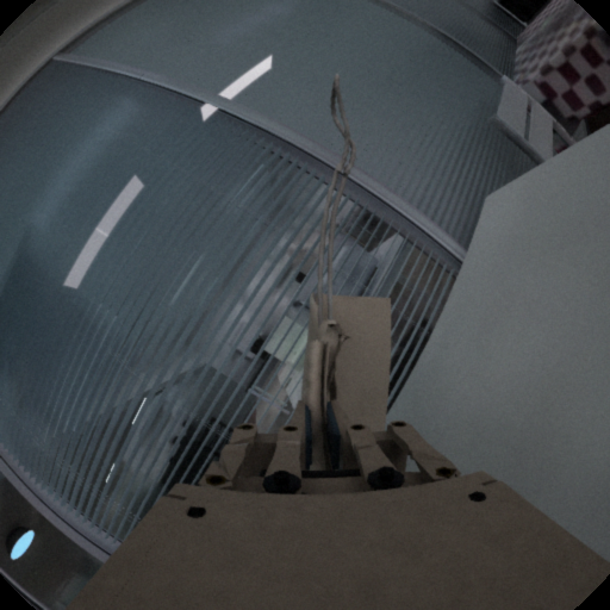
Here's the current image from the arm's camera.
Input: The beige cloth drawstring bag at pixel (361,353) is how far from the camera?
Output: 13.7 inches
Input: Please tell me the depth of the point at (316,452) as seen from the camera.
Output: 5.9 inches
Input: depth from camera for the point at (496,282)
Output: 16.0 inches
Input: Would you say the point at (487,406) is behind the point at (566,348), depth-wise, from the camera's view? Return a boolean.
Output: true
Input: I want to know how far the point at (543,464) is from the camera.
Output: 6.6 inches
Input: how far away is the point at (576,359) from the camera in this shot
Output: 7.7 inches
Input: What distance separates the point at (574,396) from the camera?
Output: 6.9 inches
Input: How far is it from the beige cloth drawstring bag at pixel (361,353) over to the point at (496,282)?
Output: 11.2 inches
